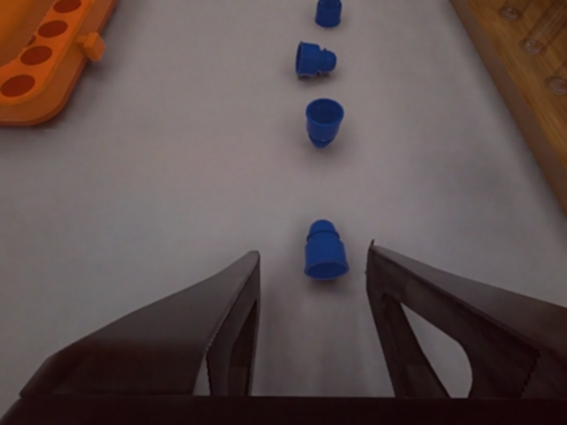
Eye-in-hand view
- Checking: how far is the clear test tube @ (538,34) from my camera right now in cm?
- 15.9cm from the camera.
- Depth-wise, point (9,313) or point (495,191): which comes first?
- Point (9,313), I think.
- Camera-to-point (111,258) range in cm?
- The camera is 12.8cm from point (111,258).
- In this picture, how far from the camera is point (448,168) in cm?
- I'd estimate 14.7cm.
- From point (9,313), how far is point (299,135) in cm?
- I get 13.8cm.
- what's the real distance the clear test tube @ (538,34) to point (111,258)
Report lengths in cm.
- About 22.4cm, straight-line.
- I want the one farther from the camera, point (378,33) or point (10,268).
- The farther one is point (378,33).
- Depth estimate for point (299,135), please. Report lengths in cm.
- It's roughly 15.7cm from the lens.
